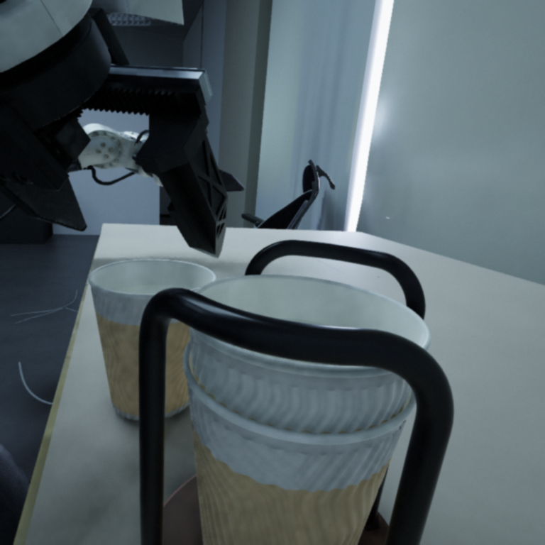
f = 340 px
> Distance of the black wire cup holder at pixel <438, 412> from camera < 3 centimetres? Reply YES or NO.
NO
> Distance of the spot at <204, 113> from camera < 29 centimetres? Reply YES or NO.
YES
> Distance of the spot at <529, 294> from camera < 98 centimetres? Reply YES or NO.
YES
> Distance of the spot at <394, 268> from camera < 6 centimetres? Reply YES or NO.
NO
> Distance of the spot at <423, 283> from camera < 100 centimetres? Reply YES or NO.
YES
> Distance of the spot at <91, 34> from camera < 20 centimetres? Reply YES or NO.
YES
> how far away is the spot at <501, 472> from the camera in this shot
In cm, please. Round it. Number only.
19
> Determine the distance from the spot at <501, 472> to the black wire cup holder at pixel <438, 412>. In cm, please. Round it. Number only.
19
